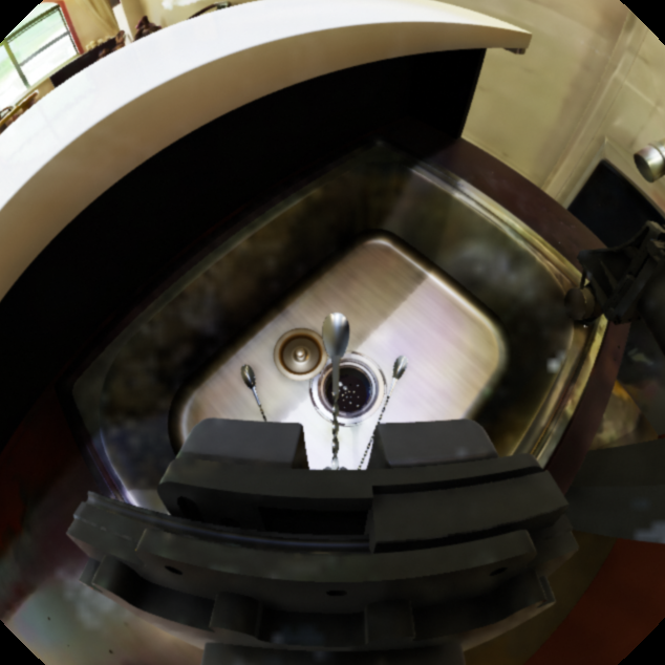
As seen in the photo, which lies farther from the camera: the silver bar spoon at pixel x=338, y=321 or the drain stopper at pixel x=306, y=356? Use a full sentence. Looking at the silver bar spoon at pixel x=338, y=321 and the drain stopper at pixel x=306, y=356, the one further back is the drain stopper.
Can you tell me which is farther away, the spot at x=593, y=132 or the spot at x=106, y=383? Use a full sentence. Checking the spot at x=593, y=132 against the spot at x=106, y=383, the farther from the camera turns out to be the spot at x=593, y=132.
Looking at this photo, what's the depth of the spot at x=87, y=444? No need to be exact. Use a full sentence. In this image, the depth of the spot at x=87, y=444 is roughly 0.24 m.
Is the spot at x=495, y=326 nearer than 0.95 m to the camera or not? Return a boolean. True
